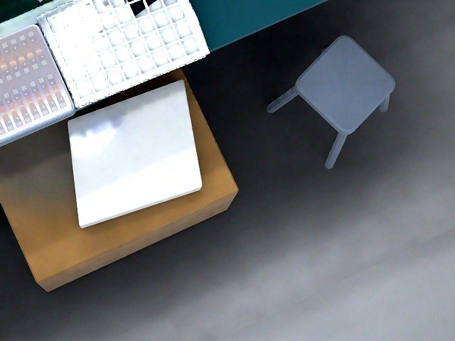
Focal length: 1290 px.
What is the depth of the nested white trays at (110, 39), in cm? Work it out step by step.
Real span ≈ 48.8 cm
Edges: (56, 62), (192, 7)
Apparent span = √((192 - 56)² + (62 - 7)²) = 147 px
Distance from the camera = focal length · real span / apparent span = 1290 · 48.8 / 147 = 428.2 cm
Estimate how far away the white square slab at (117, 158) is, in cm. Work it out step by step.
Real span ≈ 43.2 cm
Edges: (73, 173), (193, 134)
Apparent span = √((193 - 73)² + (173 - 134)²) = 126 px
Distance from the camera = focal length · real span / apparent span = 1290 · 43.2 / 126 = 442.3 cm
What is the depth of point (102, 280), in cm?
495.1
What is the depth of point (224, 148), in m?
5.065
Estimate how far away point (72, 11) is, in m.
4.280
